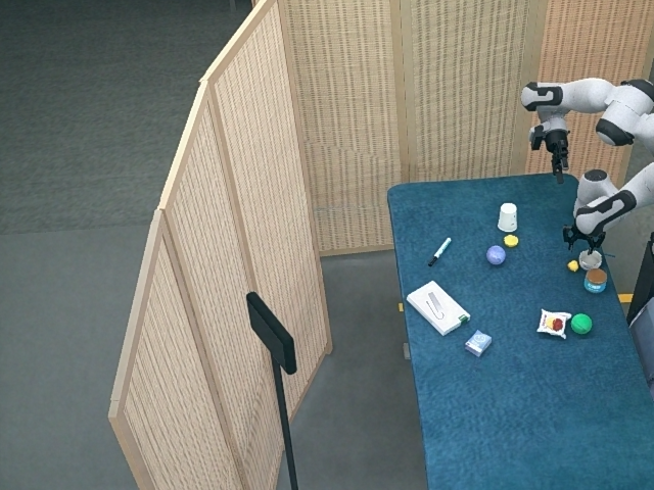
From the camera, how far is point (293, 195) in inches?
127.61

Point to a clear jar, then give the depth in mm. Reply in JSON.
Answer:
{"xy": [597, 274], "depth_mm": 3127}

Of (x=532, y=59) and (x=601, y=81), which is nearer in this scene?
(x=601, y=81)

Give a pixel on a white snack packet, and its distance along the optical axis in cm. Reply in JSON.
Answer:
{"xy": [552, 323], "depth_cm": 303.3}

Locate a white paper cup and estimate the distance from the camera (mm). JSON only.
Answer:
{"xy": [508, 222], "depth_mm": 3327}

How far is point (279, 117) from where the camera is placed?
9.794 ft

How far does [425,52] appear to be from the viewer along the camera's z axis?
141.32 inches

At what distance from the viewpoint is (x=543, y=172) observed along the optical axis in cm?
424.6

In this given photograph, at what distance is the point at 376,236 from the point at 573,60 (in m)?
1.128

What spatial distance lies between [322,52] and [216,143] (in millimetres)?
1107

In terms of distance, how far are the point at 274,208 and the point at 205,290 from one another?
0.651 metres

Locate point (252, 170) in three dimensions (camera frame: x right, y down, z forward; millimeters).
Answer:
(-222, -222, 2874)

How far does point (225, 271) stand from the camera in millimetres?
2708

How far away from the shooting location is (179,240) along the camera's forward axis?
225.5 cm

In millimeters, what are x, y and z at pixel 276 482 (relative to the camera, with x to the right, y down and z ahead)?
(-187, 878, 3543)

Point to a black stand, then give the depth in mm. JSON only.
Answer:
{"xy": [283, 339], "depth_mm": 1854}

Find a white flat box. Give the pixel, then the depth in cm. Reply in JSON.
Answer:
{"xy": [430, 308], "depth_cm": 310.2}

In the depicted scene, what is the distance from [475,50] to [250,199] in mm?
1262

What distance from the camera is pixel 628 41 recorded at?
12.392 ft

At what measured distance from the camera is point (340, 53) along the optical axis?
3550 millimetres
